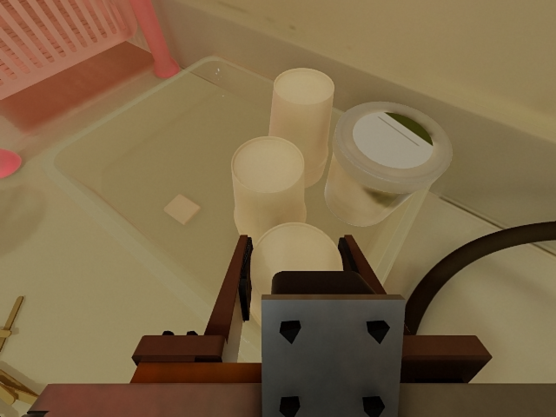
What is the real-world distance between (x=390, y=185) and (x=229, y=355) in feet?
0.471

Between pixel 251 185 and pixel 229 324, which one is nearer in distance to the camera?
pixel 229 324

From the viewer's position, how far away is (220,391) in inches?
2.24

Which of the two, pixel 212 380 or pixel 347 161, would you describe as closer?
pixel 212 380

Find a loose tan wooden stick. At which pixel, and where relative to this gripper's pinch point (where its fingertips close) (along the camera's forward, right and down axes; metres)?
[22, 393], offset (0.031, -0.199, 0.110)

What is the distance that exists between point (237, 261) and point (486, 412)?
9.2 centimetres

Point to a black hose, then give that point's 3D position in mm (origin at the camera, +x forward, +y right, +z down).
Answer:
(464,254), at (183, 153, 38)

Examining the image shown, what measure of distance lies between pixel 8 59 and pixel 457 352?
0.432 m

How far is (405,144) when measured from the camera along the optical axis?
0.569ft

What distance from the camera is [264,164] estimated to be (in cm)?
15.9

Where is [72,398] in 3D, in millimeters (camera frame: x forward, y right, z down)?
(56, -51, 47)

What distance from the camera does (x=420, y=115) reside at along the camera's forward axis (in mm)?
190

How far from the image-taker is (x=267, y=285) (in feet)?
0.386

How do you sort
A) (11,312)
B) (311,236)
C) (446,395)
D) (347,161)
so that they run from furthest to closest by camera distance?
(11,312) → (347,161) → (311,236) → (446,395)

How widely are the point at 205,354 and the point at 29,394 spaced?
8.21 inches

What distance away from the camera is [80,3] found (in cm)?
25.6

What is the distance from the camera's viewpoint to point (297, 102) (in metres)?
0.182

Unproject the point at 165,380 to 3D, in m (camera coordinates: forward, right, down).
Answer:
(0.063, -0.032, 0.048)

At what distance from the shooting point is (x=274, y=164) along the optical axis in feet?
0.523
